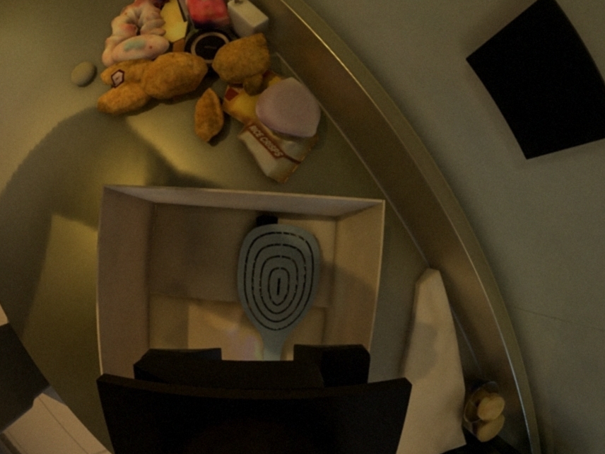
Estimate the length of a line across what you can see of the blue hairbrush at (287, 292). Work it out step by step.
Real size ≈ 8.2 cm
Endpoints: (238, 292), (316, 292)
Apparent size = 316 - 238 = 78 px
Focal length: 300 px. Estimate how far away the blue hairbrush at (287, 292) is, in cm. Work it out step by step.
Distance from the camera = focal length · real size / apparent size = 300 · 8.2 / 78 = 31.5 cm
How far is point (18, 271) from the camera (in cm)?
33.6
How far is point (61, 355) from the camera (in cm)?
33.4
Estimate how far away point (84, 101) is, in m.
0.350
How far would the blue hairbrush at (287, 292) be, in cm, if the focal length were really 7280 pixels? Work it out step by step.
Distance from the camera = focal length · real size / apparent size = 7280 · 8.2 / 78 = 765.3 cm
